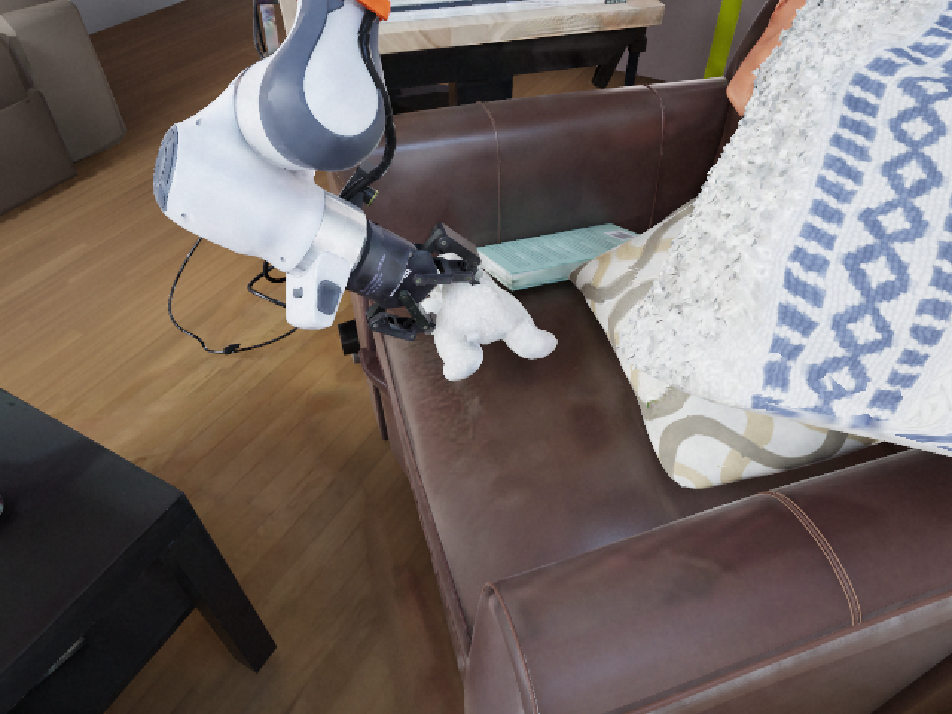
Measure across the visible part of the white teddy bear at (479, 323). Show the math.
Actual size ≈ 10.8 cm
Edge pixels: (434, 338), (525, 309)
Size in pixels = √((525 - 434)² + (338 - 309)²) = 96 px
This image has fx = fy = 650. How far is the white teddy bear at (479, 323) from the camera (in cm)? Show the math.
Depth = focal length · actual size / size in pixels = 650 · 10.8 / 96 = 73.1 cm
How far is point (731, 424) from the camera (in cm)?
63.1
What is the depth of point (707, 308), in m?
0.540
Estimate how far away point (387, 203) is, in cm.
94.1
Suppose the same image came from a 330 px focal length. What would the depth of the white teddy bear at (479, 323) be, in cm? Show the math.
Depth = focal length · actual size / size in pixels = 330 · 10.8 / 96 = 37.1 cm
